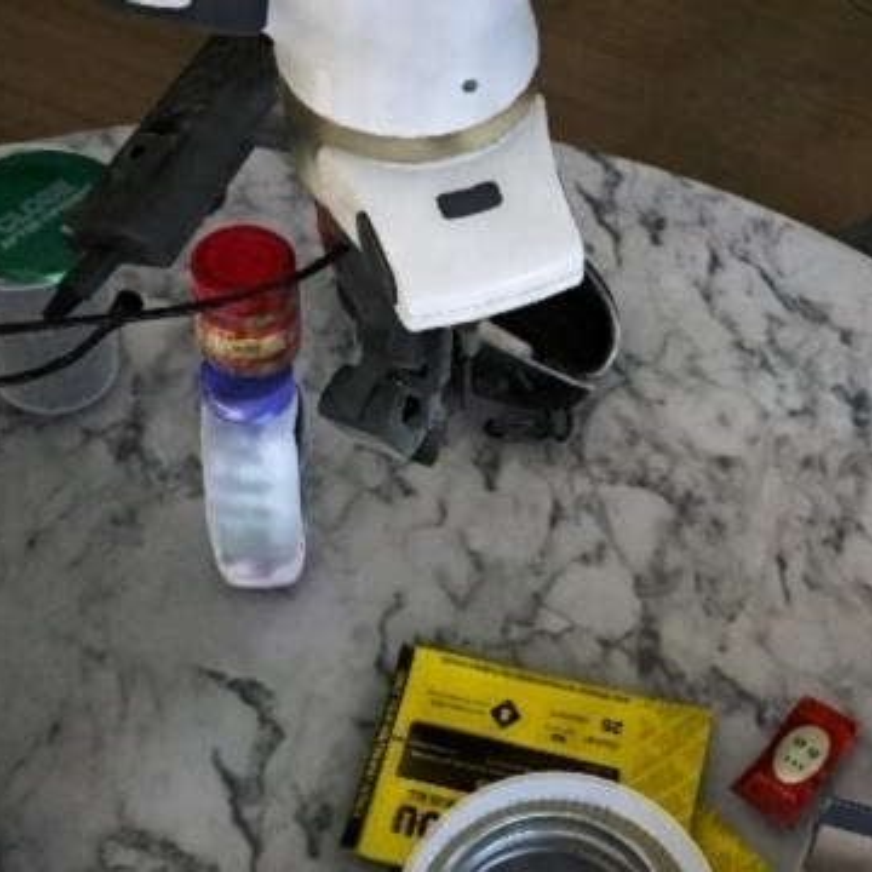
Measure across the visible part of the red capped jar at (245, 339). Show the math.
Real size: about 4.5 cm
Edge pixels: (201, 353), (300, 324)
Apparent size = sqrt((300 - 201)^2 + (353 - 324)^2) = 103 px
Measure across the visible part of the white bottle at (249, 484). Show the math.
Real size: about 4.8 cm
Edge pixels: (203, 484), (307, 484)
Apparent size = 307 - 203 = 104 px
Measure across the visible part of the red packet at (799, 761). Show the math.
Real size: about 3.1 cm
Edge pixels: (770, 742), (823, 777)
Apparent size = sqrt((823 - 770)^2 + (777 - 742)^2) = 64 px
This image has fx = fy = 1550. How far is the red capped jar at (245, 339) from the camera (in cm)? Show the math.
Distance = focal length * real size / apparent size = 1550 * 4.5 / 103 = 67.7 cm
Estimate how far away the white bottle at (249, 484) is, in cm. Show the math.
Distance = focal length * real size / apparent size = 1550 * 4.8 / 104 = 71.5 cm
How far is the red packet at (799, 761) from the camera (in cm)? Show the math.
Distance = focal length * real size / apparent size = 1550 * 3.1 / 64 = 75.1 cm
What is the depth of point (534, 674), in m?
0.74
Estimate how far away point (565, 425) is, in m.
0.87
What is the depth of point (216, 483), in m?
0.70
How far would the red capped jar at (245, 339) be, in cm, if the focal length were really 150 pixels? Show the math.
Distance = focal length * real size / apparent size = 150 * 4.5 / 103 = 6.6 cm
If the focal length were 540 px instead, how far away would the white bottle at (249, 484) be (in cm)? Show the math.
Distance = focal length * real size / apparent size = 540 * 4.8 / 104 = 24.9 cm
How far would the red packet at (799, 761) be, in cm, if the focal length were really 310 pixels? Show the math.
Distance = focal length * real size / apparent size = 310 * 3.1 / 64 = 15.0 cm
